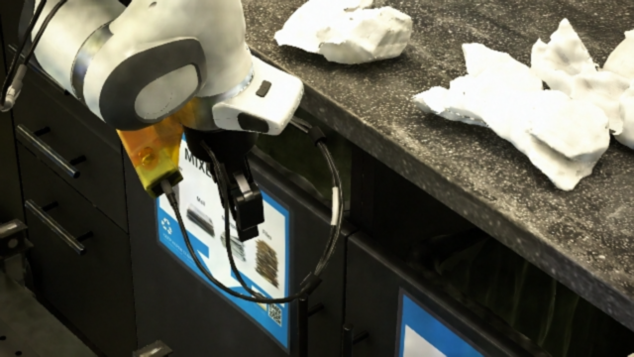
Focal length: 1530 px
If I drew a straight line from the white crumpled paper near column 560, row 152 to the drawer near column 72, row 146, how long would it be?
Answer: 0.92 m
How much distance separates the camera from the spot at pixel column 253, row 57?
Answer: 1.51 m
Please determine whether the drawer near column 72, row 146 is closer to the camera than the white crumpled paper near column 560, row 152. Reply YES or NO.
Answer: NO
is the spot at pixel column 412, row 306 behind the spot at pixel column 91, row 286 depth-wise
Reply YES or NO.
Answer: NO
Distance of the spot at pixel column 40, row 200 from the lens?
Answer: 2.38 m
Tell me the distance from the viewpoint to the spot at pixel column 343, row 306.
Answer: 1.79 m
1 m — is the spot at pixel column 117, row 329 closer than that to the camera? Reply YES or NO.
Answer: NO
